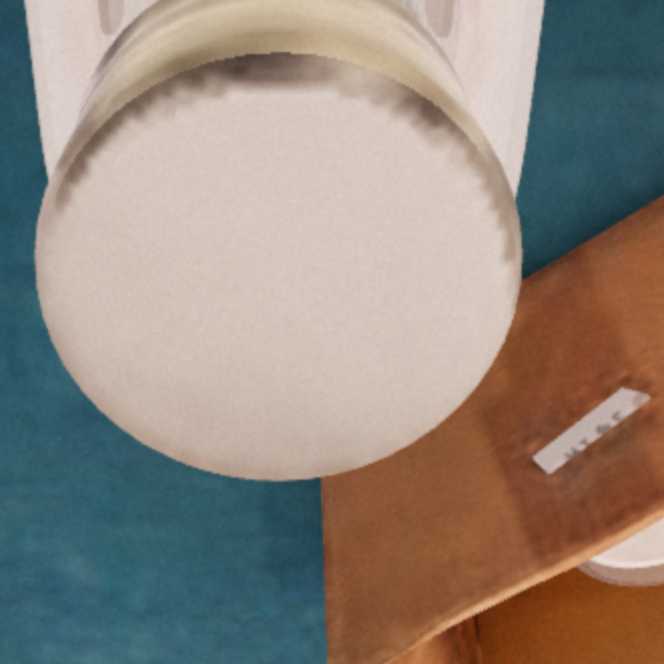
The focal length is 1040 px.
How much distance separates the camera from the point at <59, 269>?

64 mm

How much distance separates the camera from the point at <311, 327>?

67 mm

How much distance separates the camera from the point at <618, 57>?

377 mm

